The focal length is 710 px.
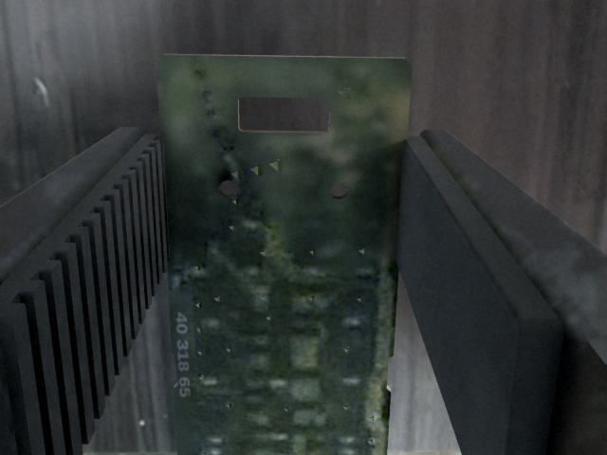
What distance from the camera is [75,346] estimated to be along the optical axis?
2.56 inches

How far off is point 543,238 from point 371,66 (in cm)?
4.7

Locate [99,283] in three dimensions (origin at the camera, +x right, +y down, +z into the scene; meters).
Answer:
(-0.021, 0.006, 0.072)

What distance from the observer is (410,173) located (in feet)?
0.326

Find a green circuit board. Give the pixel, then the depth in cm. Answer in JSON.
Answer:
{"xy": [318, 278], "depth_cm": 11.3}

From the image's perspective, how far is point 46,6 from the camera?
224 mm

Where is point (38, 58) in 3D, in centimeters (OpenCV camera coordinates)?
(-8.6, -5.5, 22.9)

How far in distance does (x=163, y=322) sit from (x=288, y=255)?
6.21 inches

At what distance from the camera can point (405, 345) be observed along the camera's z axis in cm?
26.2

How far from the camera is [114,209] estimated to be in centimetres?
7.8

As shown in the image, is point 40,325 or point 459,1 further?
point 459,1

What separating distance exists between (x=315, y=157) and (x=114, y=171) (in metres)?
0.032

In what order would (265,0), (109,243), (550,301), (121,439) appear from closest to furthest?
(550,301) < (109,243) < (265,0) < (121,439)

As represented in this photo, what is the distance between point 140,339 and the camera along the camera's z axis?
0.856 feet

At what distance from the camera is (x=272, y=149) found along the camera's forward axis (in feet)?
0.349

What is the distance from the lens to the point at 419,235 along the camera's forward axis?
0.091 meters

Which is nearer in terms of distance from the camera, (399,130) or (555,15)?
(399,130)

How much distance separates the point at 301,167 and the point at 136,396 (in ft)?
0.617
